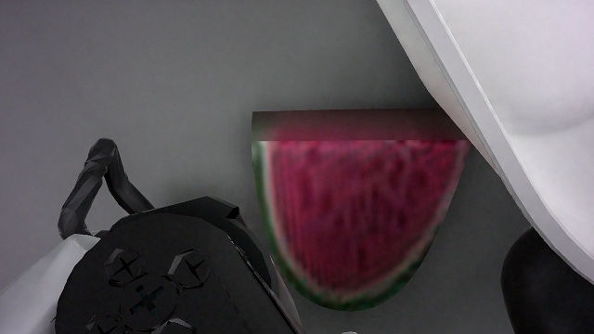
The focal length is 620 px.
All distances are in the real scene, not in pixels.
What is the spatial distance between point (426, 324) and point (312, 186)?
6.3cm

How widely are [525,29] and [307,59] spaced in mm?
62

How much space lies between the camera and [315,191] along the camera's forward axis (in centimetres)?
16.4

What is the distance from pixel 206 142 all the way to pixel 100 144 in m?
0.11

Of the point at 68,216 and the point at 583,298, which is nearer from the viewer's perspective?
the point at 68,216

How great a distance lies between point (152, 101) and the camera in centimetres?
17.1

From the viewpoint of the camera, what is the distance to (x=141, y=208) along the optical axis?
0.07 metres

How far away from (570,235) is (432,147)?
0.249ft

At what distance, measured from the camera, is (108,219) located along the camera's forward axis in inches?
6.96

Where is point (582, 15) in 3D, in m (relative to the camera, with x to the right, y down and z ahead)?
(0.080, -0.043, 0.174)

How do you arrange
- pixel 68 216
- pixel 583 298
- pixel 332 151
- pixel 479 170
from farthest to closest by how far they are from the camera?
pixel 479 170
pixel 332 151
pixel 583 298
pixel 68 216

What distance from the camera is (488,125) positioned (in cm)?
8.2

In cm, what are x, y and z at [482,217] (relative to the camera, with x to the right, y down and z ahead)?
(5.6, 1.5, 18.6)

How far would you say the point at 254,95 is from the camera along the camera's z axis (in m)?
0.17

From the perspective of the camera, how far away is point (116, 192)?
0.07 meters

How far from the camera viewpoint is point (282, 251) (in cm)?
16.6

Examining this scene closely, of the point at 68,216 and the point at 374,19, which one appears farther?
the point at 374,19

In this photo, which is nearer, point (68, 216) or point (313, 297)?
point (68, 216)

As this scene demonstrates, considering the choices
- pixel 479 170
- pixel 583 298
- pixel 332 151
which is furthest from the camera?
pixel 479 170

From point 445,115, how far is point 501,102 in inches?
0.70

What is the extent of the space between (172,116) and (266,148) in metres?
0.03

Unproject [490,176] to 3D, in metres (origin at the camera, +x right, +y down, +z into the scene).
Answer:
(0.057, 0.003, 0.184)

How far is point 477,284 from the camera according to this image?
0.626ft
